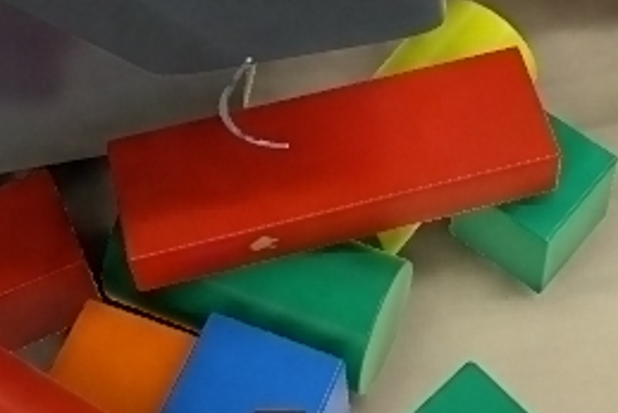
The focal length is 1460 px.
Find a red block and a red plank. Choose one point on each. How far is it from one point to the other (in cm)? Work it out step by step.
Red block: pixel (5, 254), depth ~ 30.5 cm
Red plank: pixel (199, 208), depth ~ 28.9 cm
Offset across the image ~ 4.4 cm
Depth offset = 30.5 - 28.9 = 1.6 cm
Total distance = sqrt(offset across the image**2 + depth offset**2) = sqrt(4.4**2 + 1.6**2) = 4.7 cm
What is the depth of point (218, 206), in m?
0.289
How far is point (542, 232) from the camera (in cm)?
30.5
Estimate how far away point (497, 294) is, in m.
0.326
